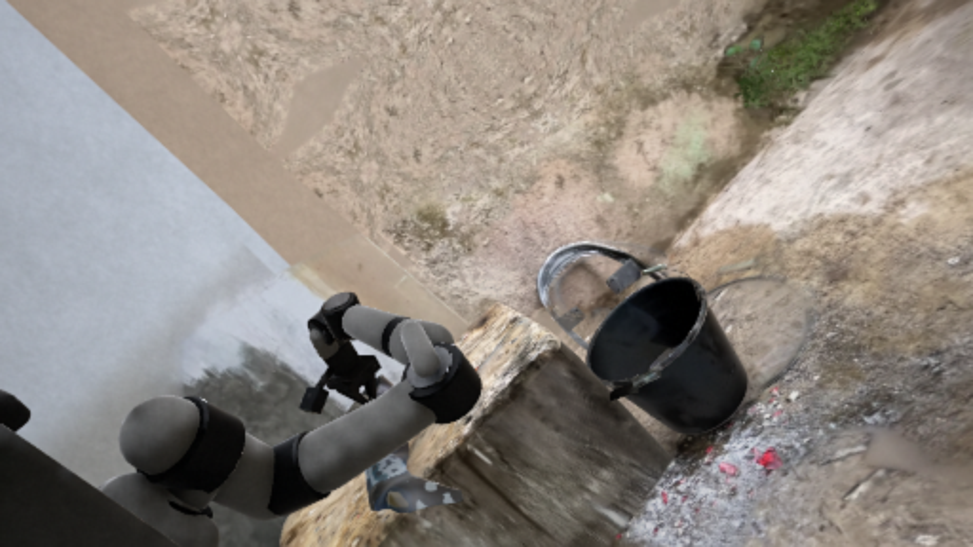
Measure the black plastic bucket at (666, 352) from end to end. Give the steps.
Physical size ≈ 33.3 cm
Opposite edges: (629, 294), (699, 433)
Apparent size = √((699 - 629)² + (433 - 294)²) = 156 px
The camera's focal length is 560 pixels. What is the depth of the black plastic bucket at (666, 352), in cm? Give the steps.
Depth = focal length × physical size / apparent size = 560 × 33.3 / 156 = 119.5 cm
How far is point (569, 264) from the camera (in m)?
1.65
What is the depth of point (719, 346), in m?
1.09
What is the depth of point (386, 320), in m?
0.82
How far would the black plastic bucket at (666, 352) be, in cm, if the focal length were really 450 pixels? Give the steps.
Depth = focal length × physical size / apparent size = 450 × 33.3 / 156 = 96.1 cm
